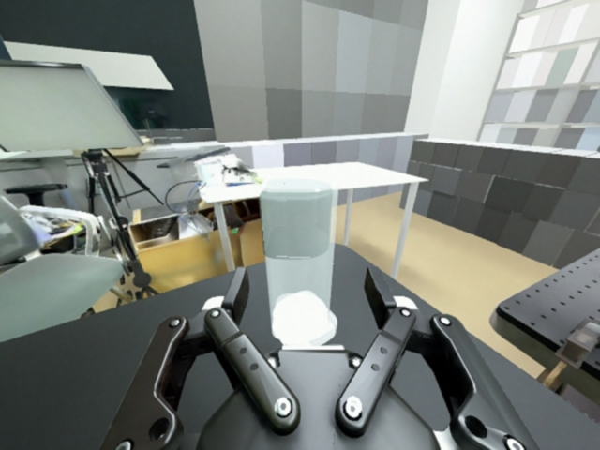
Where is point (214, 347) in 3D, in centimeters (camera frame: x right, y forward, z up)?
(-4.6, 11.9, -6.5)

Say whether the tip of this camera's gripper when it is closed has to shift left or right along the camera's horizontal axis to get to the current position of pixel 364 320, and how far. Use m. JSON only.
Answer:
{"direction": "right", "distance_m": 0.089}

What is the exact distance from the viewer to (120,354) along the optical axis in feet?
0.920

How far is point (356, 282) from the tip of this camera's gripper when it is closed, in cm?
25.3

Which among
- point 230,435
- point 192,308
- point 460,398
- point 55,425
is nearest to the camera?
point 230,435

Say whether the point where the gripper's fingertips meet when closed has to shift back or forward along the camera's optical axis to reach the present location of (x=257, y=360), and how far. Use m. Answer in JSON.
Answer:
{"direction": "back", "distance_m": 0.084}

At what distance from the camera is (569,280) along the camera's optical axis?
0.389 m

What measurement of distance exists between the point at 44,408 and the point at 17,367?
0.087m

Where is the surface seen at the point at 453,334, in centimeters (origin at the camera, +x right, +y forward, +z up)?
(7.3, 10.6, -5.2)

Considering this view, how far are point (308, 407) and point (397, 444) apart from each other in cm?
3.1

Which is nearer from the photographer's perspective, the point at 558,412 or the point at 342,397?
the point at 342,397

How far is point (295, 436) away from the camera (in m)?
0.075

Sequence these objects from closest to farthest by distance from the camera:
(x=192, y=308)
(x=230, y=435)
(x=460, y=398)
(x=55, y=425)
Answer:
(x=230, y=435) → (x=460, y=398) → (x=55, y=425) → (x=192, y=308)

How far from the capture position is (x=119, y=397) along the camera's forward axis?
0.782 ft

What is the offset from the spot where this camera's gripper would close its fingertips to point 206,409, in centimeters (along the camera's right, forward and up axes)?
(-10.1, 5.3, -15.6)

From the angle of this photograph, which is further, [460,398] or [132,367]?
[132,367]

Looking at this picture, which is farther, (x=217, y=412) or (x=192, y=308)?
(x=192, y=308)

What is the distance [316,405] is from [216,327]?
0.187 ft

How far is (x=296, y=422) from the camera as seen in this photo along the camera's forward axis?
2.93 inches

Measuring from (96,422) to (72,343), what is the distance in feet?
0.429

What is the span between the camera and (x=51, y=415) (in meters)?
0.224

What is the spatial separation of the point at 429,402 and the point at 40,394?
41.6 centimetres

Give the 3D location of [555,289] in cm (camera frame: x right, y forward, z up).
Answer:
(42.4, 37.0, -10.6)

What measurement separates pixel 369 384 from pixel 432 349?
0.052 metres

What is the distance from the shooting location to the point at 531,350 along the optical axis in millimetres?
307

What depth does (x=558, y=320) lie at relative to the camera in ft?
1.030

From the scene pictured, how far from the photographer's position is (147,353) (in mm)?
97
